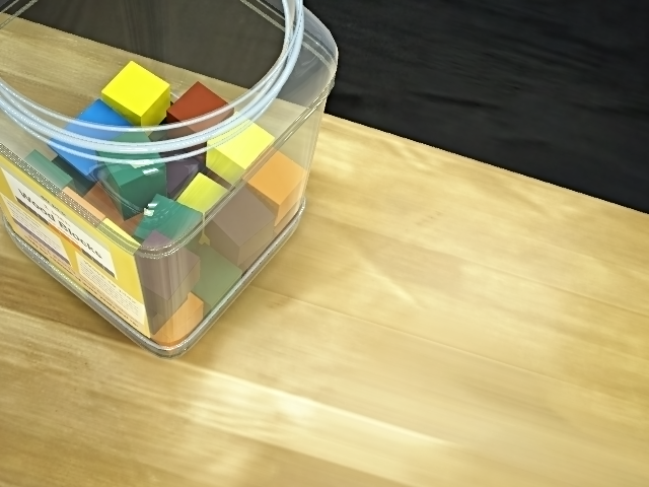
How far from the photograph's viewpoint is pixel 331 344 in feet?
1.451

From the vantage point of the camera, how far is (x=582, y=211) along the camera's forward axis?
19.75 inches

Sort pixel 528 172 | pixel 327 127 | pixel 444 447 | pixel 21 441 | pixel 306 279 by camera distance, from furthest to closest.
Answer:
pixel 528 172, pixel 327 127, pixel 306 279, pixel 444 447, pixel 21 441

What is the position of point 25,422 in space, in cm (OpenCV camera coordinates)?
(-14.6, 8.7, 40.2)

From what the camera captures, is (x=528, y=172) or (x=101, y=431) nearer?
(x=101, y=431)

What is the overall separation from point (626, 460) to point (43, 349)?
31.1 centimetres

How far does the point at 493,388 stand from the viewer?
446 mm

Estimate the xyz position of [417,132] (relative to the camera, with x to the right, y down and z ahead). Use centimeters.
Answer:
(15.8, -18.9, 140.5)

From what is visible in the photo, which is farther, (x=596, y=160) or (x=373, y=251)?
(x=596, y=160)

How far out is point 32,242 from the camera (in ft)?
1.317

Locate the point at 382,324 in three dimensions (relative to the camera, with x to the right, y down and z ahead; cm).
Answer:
(3.2, 4.4, 45.2)

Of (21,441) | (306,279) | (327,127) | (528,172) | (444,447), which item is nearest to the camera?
(21,441)

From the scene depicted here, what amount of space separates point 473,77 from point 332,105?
0.883ft

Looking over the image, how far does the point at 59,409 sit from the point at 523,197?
0.952 ft

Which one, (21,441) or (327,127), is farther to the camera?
(327,127)

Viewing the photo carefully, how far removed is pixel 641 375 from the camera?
18.18 inches

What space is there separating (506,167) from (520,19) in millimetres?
330

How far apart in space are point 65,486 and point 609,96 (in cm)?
133.7

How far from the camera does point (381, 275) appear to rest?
46.4cm

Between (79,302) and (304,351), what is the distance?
0.121 metres

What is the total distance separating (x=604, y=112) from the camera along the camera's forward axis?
148.4cm

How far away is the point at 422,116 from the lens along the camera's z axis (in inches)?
55.92

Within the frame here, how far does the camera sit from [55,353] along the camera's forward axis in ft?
1.372
